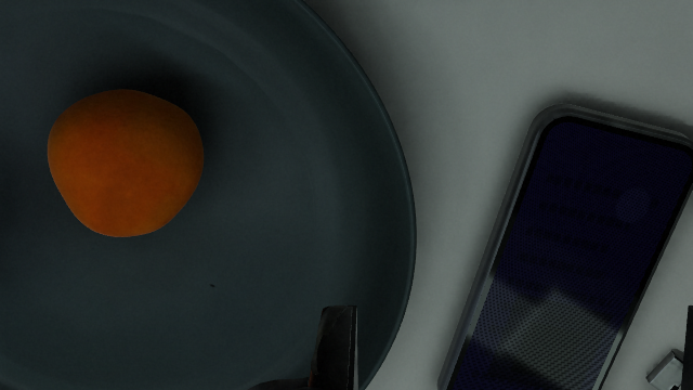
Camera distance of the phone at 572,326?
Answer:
13.8 in.
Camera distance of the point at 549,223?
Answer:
13.0 in.
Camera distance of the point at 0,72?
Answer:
12.2 in.
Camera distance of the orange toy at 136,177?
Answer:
11.0 in.
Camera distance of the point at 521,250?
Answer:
13.2 in.
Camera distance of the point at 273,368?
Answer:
14.3 in.
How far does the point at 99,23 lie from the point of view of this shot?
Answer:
12.0 in.
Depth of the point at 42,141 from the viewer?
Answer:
12.7 in.
